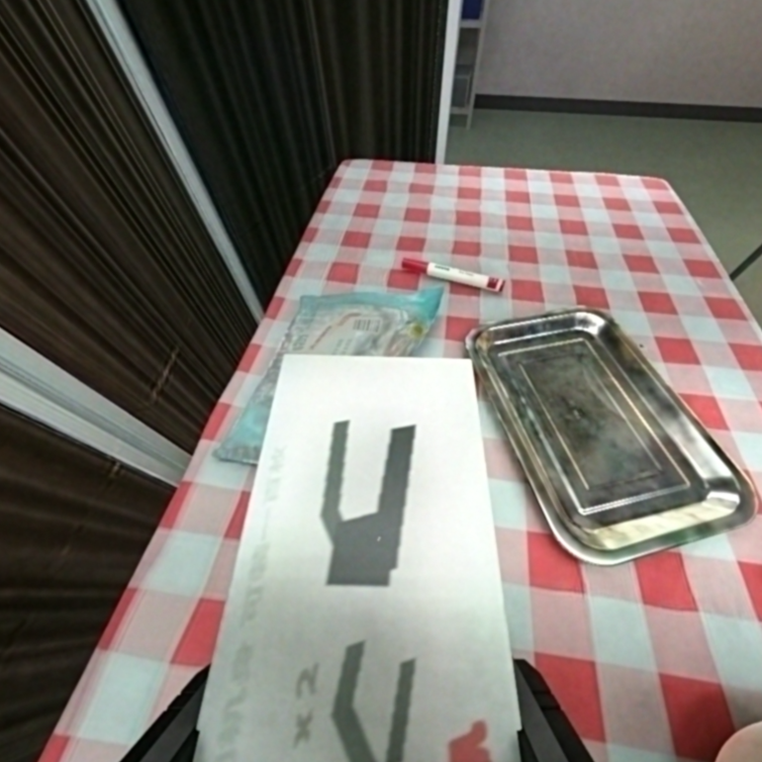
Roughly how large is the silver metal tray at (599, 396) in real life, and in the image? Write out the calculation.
Actual span ≈ 25.8 cm
Opposite edges: (558, 309), (671, 549)
Span in the image = sqrt((671 - 558)^2 + (549 - 309)^2) = 265 px
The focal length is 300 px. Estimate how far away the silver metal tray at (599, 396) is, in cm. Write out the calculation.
Distance from the camera = focal length * actual span / span in the image = 300 * 25.8 / 265 = 29.2 cm
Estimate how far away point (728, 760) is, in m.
0.159
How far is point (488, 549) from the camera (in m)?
0.072
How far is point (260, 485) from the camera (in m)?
0.080
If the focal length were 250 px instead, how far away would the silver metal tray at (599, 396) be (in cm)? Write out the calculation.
Distance from the camera = focal length * actual span / span in the image = 250 * 25.8 / 265 = 24.3 cm
